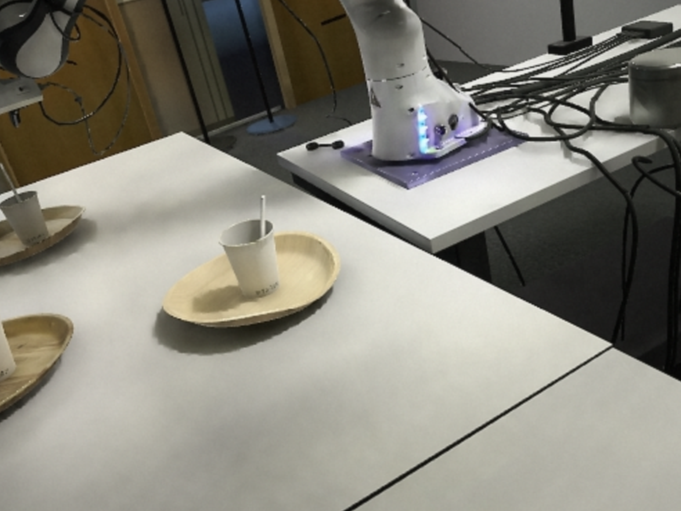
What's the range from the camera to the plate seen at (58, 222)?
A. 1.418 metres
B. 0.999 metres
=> A
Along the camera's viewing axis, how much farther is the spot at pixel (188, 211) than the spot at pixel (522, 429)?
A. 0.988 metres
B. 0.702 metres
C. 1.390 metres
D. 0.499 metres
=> B
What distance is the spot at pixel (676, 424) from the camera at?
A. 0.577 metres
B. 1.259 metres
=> A
